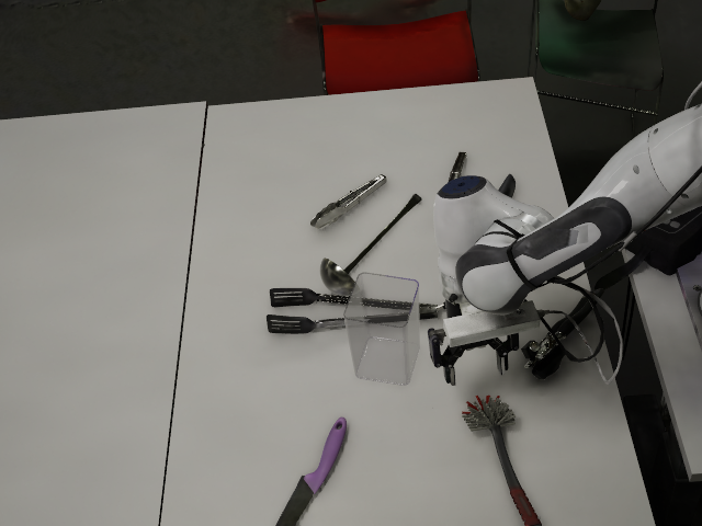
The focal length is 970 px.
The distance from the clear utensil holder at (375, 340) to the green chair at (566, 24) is one hundred fifty-nine centimetres.
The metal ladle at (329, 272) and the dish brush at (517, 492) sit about fifty-two centimetres from each other.
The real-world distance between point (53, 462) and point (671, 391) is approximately one hundred two centimetres.
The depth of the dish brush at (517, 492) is one hundred forty-eight centimetres.
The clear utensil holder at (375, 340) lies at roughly one hundred fifty-seven centimetres from the camera.
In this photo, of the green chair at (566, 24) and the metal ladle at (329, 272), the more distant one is the green chair.
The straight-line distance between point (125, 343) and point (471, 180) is seventy-seven centimetres.
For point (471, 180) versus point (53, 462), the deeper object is point (53, 462).
